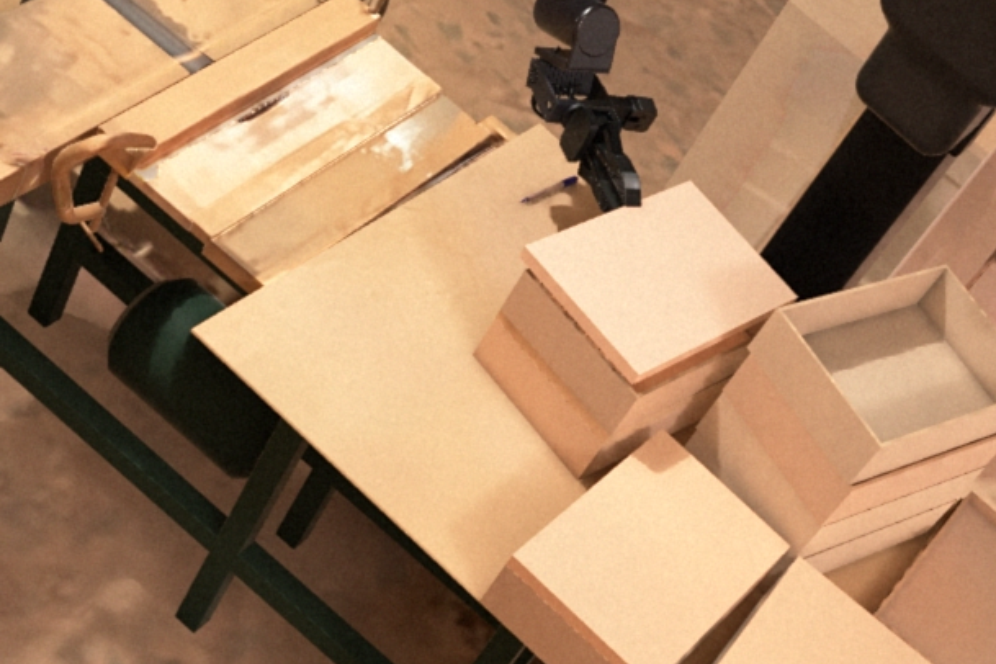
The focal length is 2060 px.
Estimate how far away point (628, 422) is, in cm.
271.8
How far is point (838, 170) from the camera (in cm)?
333.2
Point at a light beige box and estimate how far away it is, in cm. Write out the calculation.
Position in the image: (833, 362)
Endpoints: (839, 291), (954, 447)
Span in the image = √((954 − 839)² + (447 − 291)²) = 194 px
True span ≈ 26.0 cm
Distance from the camera = focal length × true span / span in the image = 2060 × 26.0 / 194 = 276.1 cm
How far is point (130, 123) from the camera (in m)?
2.790
